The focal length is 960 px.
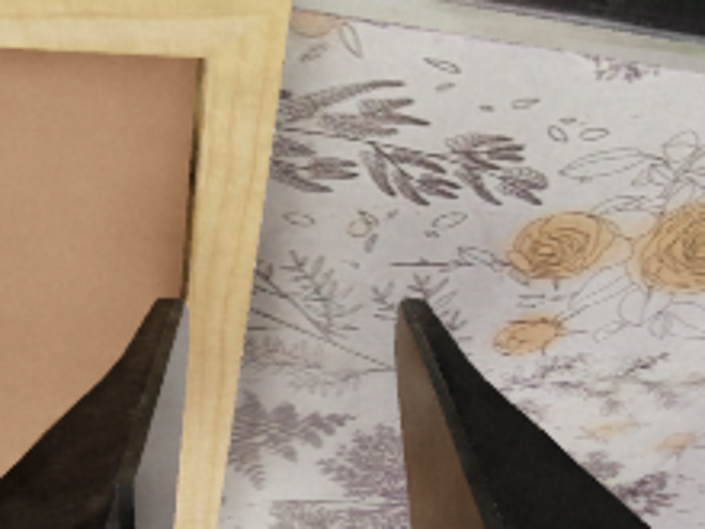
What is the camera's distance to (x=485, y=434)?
0.149 m

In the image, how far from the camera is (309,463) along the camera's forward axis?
1.117 ft

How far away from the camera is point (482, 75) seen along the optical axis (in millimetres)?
222

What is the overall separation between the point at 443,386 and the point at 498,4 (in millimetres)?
103

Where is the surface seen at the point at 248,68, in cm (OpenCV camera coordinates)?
(-2.1, -3.9, 19.1)

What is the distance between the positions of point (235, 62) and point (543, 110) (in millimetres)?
81

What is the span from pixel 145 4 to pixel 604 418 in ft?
0.746

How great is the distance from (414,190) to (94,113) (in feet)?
0.280

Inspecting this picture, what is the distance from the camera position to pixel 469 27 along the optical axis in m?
0.215

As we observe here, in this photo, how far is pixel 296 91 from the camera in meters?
0.219

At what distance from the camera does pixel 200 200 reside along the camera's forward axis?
0.709 feet

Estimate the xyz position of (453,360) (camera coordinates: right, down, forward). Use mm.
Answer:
(17, 16, 169)

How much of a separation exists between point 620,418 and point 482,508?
220 mm

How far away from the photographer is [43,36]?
179mm

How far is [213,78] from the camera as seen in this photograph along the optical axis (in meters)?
0.191

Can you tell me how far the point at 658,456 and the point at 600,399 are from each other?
0.050 meters

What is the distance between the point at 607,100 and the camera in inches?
9.15

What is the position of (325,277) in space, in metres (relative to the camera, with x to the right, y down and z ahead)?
(-0.008, 0.003, 0.268)
